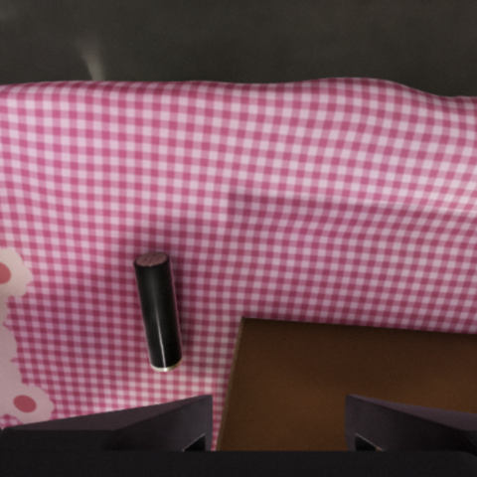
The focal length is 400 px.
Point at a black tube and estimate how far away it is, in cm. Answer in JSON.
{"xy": [158, 354], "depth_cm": 24.3}
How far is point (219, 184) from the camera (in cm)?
22.3
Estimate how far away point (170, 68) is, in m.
0.593
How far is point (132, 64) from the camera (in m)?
0.590
